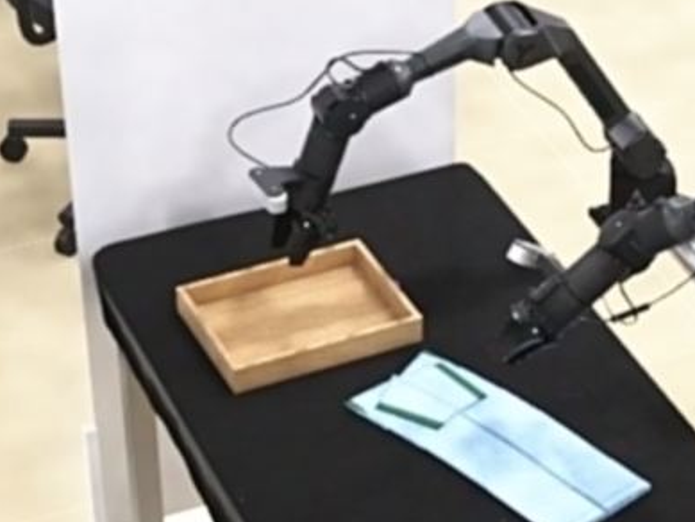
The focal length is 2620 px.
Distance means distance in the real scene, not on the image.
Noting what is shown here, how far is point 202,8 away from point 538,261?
0.673m

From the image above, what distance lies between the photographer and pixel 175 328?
3.609 metres

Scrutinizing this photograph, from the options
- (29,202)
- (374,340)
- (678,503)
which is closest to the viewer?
(678,503)

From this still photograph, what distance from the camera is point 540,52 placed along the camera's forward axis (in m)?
3.480

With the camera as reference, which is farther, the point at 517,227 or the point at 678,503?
the point at 517,227

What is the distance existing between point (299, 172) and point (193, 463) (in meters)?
0.411

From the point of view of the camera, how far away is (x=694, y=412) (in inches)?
181.03

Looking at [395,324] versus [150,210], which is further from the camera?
[150,210]

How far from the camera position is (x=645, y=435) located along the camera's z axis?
11.131 ft

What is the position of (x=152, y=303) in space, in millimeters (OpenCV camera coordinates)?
(-270, 59, 3658)

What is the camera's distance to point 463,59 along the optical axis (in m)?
3.479

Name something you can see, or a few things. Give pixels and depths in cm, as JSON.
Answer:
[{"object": "box", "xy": [292, 336], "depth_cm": 357.9}]

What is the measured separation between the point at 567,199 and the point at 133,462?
4.961 ft

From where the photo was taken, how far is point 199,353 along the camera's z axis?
356.0 centimetres

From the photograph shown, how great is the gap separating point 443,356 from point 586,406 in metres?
0.219

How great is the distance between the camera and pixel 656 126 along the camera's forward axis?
17.682ft

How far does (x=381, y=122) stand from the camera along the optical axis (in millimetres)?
3881

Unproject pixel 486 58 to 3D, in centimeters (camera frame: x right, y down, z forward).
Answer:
(18.5, -26.9, 347.1)
